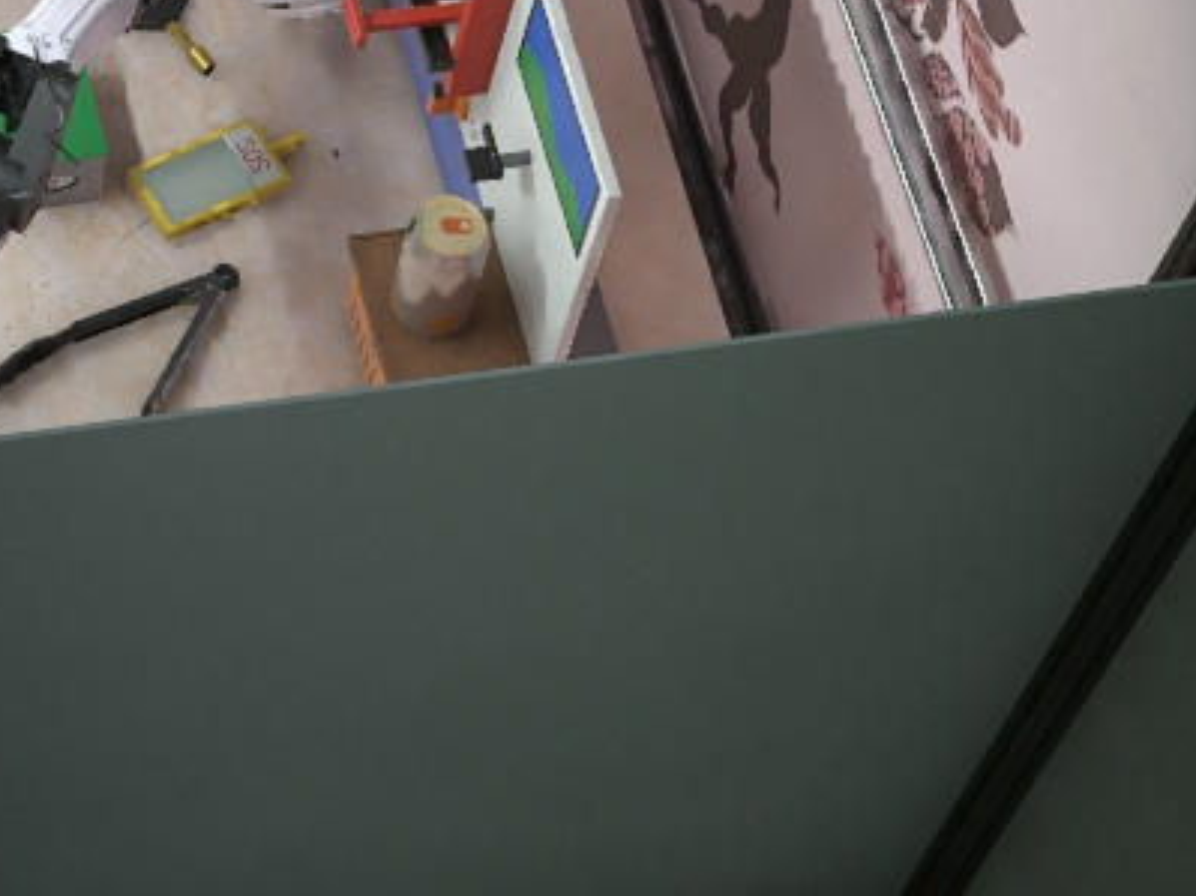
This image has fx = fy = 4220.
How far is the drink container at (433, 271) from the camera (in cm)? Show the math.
True span ≈ 6.3 cm
Edges: (400, 254), (478, 276)
Span in the image = √((478 − 400)² + (276 − 254)²) = 81 px
Distance from the camera = focal length × true span ÷ span in the image = 4220 × 6.3 ÷ 81 = 328.2 cm
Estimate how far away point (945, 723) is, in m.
3.022
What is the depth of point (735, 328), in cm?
354.1
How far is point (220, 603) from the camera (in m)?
2.587
